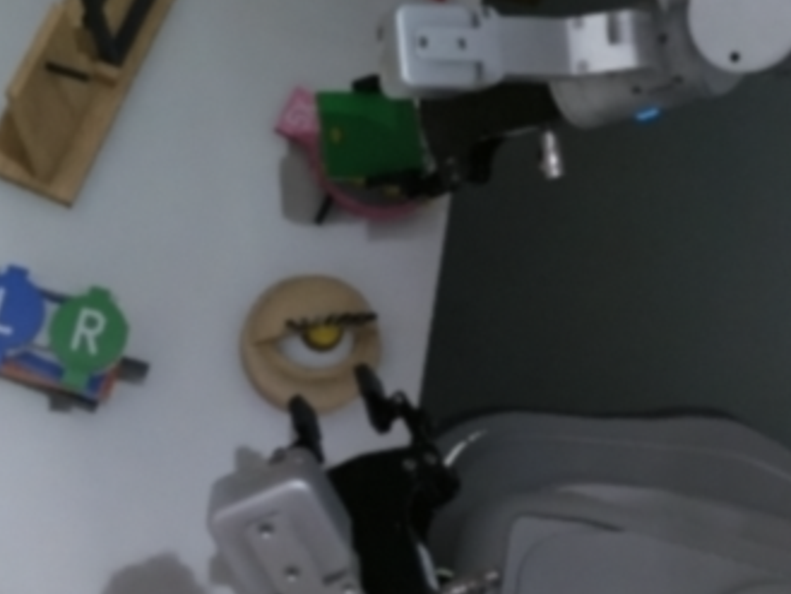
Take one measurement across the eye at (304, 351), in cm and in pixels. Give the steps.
Actual size ≈ 8.8 cm
Edge pixels: (260, 396), (360, 296)
Apparent size = √((360 − 260)² + (396 − 296)²) = 141 px
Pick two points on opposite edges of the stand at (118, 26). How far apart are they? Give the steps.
Actual size ≈ 6.6 cm
Edge pixels: (65, 0), (151, 43)
Apparent size = √((151 − 65)² + (43 − 0)²) = 96 px
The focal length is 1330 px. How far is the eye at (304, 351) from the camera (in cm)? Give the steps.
Distance = focal length × actual size / apparent size = 1330 × 8.8 / 141 = 83.0 cm
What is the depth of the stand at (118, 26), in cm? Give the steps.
Distance = focal length × actual size / apparent size = 1330 × 6.6 / 96 = 91.4 cm
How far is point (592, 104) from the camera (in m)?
0.689
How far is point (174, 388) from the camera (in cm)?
82.3
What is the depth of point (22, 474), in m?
0.786
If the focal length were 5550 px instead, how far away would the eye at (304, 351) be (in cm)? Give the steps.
Distance = focal length × actual size / apparent size = 5550 × 8.8 / 141 = 346.4 cm
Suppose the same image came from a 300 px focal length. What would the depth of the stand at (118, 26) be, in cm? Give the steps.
Distance = focal length × actual size / apparent size = 300 × 6.6 / 96 = 20.6 cm
